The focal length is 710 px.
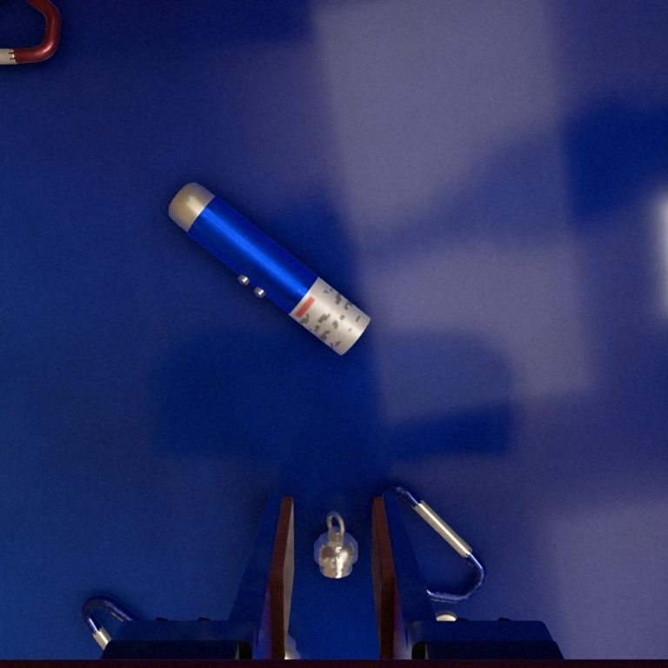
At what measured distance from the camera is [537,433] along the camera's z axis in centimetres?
21.4

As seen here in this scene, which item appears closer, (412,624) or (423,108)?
(412,624)

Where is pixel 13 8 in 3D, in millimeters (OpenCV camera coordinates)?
(-85, -87, 190)

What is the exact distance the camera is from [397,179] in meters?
0.20

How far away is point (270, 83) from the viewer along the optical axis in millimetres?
194

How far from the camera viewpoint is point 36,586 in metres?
0.23

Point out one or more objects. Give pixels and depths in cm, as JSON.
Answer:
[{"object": "silver end cap", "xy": [330, 545], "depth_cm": 21.0}, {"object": "blue carabiner clip", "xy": [402, 490], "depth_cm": 21.4}, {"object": "blue pen light", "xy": [317, 310], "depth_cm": 19.2}]

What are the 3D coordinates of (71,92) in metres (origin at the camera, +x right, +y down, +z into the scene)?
(-0.071, -0.066, 0.194)

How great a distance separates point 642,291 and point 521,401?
46mm

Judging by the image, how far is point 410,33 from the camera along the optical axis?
19.1cm

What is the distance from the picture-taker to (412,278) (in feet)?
0.67

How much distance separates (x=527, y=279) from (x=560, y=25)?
68 mm

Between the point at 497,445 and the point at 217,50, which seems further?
the point at 497,445

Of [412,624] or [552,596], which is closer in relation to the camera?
[412,624]

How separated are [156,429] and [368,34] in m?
0.13

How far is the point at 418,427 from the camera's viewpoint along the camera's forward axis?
21.3 cm

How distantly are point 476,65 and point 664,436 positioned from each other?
12.1 cm

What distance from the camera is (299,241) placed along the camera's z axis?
0.20 metres
